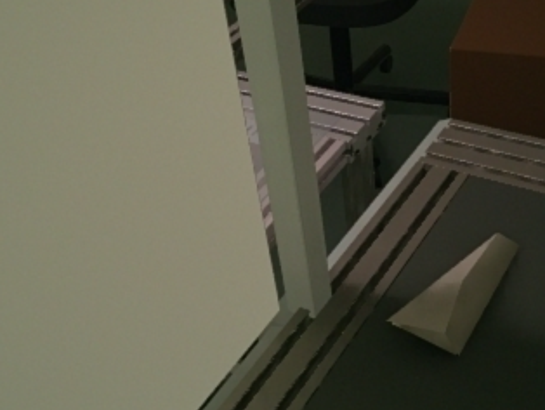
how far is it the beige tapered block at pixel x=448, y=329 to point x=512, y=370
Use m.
0.060 m
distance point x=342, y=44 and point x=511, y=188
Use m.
1.433 m
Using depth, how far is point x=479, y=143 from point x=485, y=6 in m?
0.442 m
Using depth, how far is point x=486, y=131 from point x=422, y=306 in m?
0.306 m
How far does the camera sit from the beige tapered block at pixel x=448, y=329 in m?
0.644 m
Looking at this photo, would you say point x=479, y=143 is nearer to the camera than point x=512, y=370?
no
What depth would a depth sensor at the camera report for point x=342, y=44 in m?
2.188 m
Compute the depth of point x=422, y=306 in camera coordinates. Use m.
0.666 m
